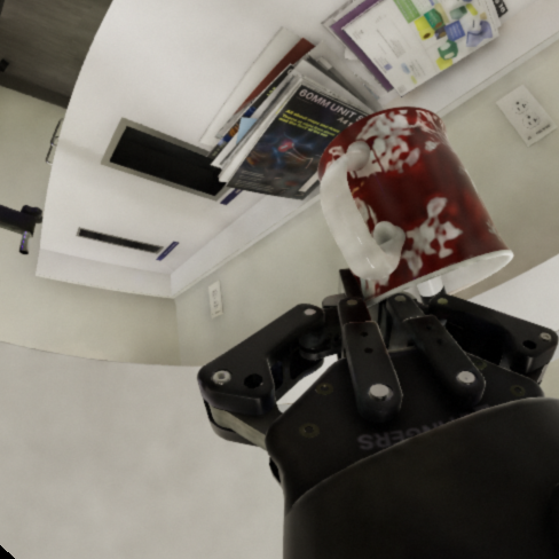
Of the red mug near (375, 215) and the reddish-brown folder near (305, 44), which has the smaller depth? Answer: The red mug
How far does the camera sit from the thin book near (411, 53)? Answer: ~40.3 cm
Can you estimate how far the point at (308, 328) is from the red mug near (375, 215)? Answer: ~6.1 cm
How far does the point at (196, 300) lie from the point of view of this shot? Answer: ~115.6 cm
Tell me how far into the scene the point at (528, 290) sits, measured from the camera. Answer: ~16.8 cm
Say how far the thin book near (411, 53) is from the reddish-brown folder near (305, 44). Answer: ~19.9 cm
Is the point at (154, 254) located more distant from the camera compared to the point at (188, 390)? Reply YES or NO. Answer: YES
